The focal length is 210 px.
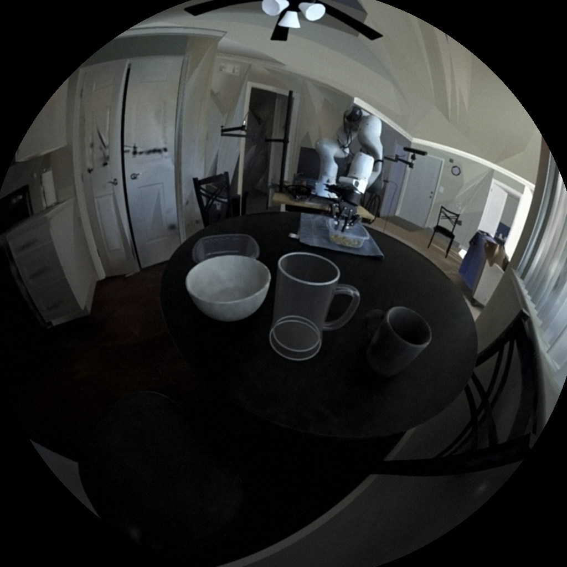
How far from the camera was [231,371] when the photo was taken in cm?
30.0

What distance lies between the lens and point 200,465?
33.3cm

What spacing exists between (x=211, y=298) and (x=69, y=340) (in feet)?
5.290

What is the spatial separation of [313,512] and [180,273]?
1.062m

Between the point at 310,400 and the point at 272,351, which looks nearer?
the point at 310,400

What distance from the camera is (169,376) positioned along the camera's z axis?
37.55 inches

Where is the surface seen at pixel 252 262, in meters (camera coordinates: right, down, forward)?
(-0.066, -0.045, 0.435)

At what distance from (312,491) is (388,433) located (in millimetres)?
746

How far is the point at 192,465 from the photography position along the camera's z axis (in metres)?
0.328

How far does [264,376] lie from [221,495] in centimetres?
37.0

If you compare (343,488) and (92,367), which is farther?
(92,367)

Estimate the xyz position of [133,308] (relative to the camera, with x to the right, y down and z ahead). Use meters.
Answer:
(-1.190, 0.200, 1.323)

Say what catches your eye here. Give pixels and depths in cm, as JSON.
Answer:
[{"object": "blue grey towel", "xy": [308, 235], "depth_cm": 78.5}, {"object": "clear glass mug", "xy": [298, 294], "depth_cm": 26.0}, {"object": "white bowl", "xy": [229, 298], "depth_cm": 43.3}, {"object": "grey mug", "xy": [411, 328], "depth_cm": 30.8}, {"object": "chair", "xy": [201, 496], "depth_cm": 26.3}]

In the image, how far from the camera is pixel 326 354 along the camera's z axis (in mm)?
348

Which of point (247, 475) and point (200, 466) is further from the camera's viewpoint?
point (247, 475)

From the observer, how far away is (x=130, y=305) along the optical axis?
52.80 inches

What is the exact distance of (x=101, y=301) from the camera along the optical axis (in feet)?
4.292

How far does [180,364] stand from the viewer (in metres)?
1.031
